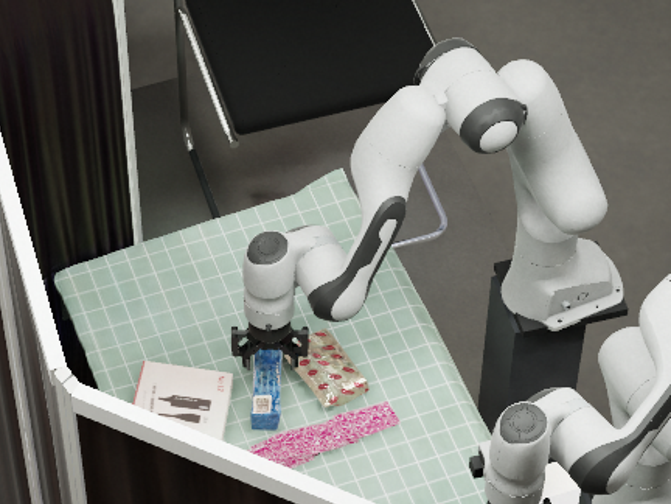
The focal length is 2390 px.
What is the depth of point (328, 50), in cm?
519.1
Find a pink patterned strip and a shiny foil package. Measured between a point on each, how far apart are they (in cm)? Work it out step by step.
Pink patterned strip: pixel (295, 439), depth ≈ 427.4 cm
Shiny foil package: pixel (342, 375), depth ≈ 431.4 cm
Gap in the image plane ≈ 14.3 cm
Depth gap = 431.4 − 427.4 = 4.0 cm
Straight-line distance = √(gap in the image plane² + depth gap²) = √(14.3² + 4.0²) = 14.8 cm
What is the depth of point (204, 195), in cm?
558.6
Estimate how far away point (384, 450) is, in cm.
426.5
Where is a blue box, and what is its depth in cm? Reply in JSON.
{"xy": [266, 391], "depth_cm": 429.1}
